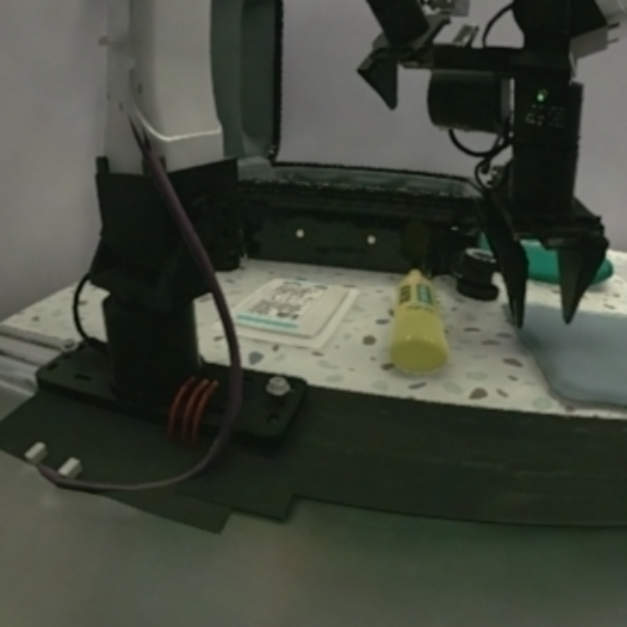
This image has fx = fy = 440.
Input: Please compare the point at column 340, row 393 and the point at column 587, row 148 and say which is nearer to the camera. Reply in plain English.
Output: The point at column 340, row 393 is closer.
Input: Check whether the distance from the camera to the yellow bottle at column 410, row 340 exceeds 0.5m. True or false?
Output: False
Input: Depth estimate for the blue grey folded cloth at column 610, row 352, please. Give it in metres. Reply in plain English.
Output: Approximately 0.348m.
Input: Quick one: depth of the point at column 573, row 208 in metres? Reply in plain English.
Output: Close to 0.312m.
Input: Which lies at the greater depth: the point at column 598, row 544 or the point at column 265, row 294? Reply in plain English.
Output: The point at column 265, row 294, I'd say.
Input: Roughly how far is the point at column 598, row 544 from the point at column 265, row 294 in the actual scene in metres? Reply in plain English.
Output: I'd say 0.367m.
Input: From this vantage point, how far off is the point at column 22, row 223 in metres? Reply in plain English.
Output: I'd say 0.449m.
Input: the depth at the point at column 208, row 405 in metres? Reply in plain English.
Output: 0.263m from the camera.
